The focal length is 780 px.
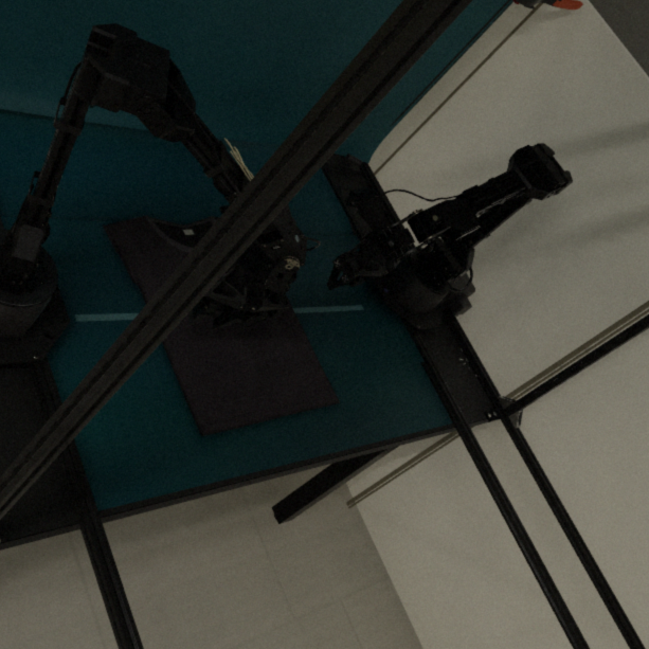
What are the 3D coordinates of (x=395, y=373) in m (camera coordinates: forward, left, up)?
(1.572, -0.144, -0.098)

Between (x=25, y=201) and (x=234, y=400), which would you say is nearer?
(x=25, y=201)

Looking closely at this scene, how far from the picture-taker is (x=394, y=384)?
1.548 meters

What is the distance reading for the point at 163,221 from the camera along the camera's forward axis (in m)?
1.385

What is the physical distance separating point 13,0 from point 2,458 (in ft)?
2.209

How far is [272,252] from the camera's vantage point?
1002mm

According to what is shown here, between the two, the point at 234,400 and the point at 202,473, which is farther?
the point at 234,400

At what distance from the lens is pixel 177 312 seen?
22.48 inches

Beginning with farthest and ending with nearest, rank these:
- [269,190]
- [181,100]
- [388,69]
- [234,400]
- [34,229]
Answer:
[234,400]
[34,229]
[181,100]
[269,190]
[388,69]

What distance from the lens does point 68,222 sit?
125.2 cm

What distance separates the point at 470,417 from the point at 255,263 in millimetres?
760

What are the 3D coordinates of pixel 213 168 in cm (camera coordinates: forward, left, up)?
(88.3, 12.7, 17.8)

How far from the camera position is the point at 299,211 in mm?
1684

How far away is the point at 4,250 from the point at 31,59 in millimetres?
426

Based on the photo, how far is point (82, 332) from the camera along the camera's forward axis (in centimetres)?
115.0

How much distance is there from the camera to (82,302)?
1.181 meters

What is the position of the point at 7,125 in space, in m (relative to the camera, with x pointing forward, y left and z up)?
(1.290, 0.527, 0.331)

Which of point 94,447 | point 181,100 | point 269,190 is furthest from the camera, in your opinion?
point 94,447

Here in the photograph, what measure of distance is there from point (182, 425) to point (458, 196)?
23.95 inches

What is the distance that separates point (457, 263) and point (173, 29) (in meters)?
0.743

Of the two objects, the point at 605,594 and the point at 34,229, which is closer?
the point at 34,229

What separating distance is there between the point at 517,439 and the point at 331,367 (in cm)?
50.2

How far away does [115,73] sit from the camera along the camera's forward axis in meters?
0.758
